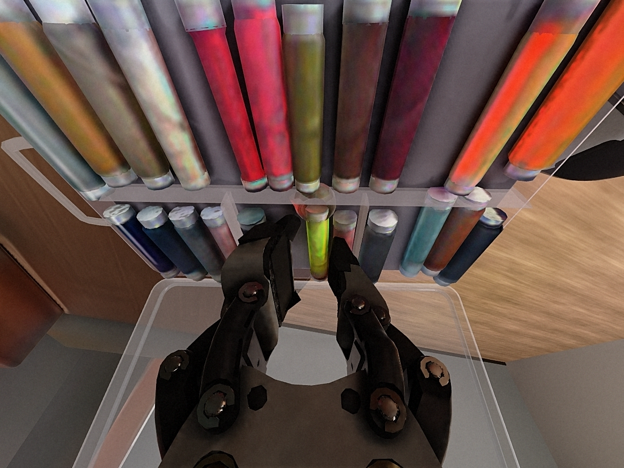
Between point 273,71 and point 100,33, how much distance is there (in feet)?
0.18

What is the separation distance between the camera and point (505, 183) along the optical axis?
0.11 m

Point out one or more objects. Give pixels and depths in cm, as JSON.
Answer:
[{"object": "teal spool", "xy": [424, 229], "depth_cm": 11.7}, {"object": "orange-yellow spool", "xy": [551, 136], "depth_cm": 7.8}, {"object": "red spool", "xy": [201, 19], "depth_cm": 5.9}, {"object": "yellow-green spool", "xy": [314, 238], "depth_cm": 12.3}, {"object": "pink spool", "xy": [261, 68], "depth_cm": 6.6}]

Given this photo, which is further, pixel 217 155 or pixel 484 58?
pixel 217 155

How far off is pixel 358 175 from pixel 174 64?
3.13 inches

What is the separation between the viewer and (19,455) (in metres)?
0.51

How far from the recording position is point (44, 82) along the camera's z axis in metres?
0.07

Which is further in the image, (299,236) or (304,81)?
(299,236)

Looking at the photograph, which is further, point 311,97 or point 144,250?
point 144,250

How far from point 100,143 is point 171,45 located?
0.165 ft

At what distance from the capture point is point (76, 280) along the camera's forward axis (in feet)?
0.82

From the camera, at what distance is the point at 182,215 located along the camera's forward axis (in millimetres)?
118

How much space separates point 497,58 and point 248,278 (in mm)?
118

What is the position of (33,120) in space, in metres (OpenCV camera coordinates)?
(-0.106, -0.043, 0.081)

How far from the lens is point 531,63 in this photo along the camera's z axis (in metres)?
0.06

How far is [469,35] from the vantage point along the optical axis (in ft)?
0.22

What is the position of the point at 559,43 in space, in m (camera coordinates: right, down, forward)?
(0.069, -0.053, 0.060)

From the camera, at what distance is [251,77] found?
6.8 cm
